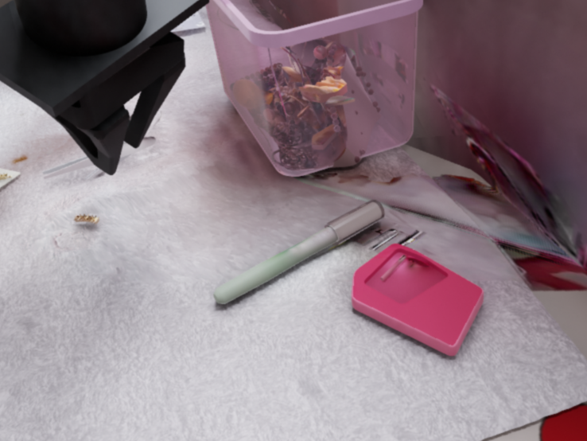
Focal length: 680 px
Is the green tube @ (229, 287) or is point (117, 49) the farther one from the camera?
I think the green tube @ (229, 287).
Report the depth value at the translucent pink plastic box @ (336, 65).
Roughly 43 cm.
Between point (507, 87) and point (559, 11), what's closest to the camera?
Point (559, 11).
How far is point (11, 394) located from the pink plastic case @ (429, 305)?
That's roughly 22 cm.
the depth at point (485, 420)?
That's 30 cm.
